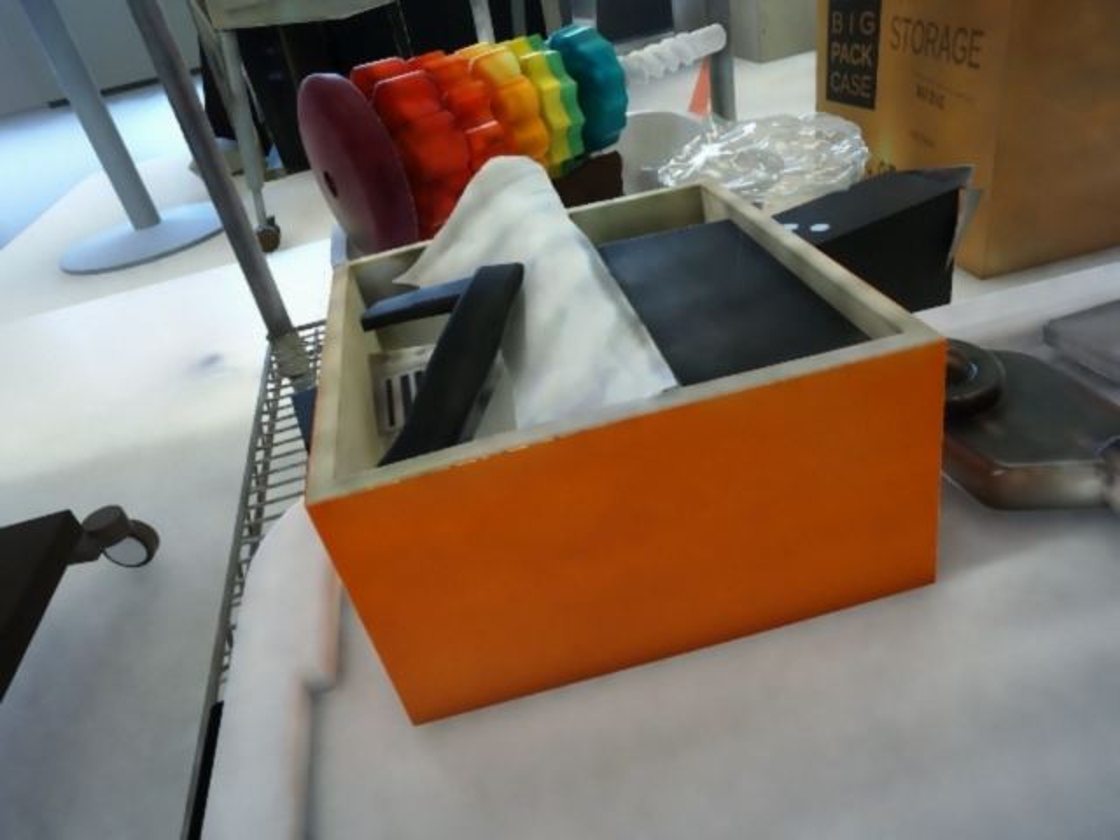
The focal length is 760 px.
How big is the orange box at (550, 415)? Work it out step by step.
Physical span ≈ 13.2 cm
Opposite edges: (306, 482), (916, 317)
Span in pixels = √((916 − 306)² + (482 − 317)²) = 632 px
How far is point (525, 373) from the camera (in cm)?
19.7
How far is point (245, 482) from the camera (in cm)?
58.1
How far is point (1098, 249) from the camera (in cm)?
88.5
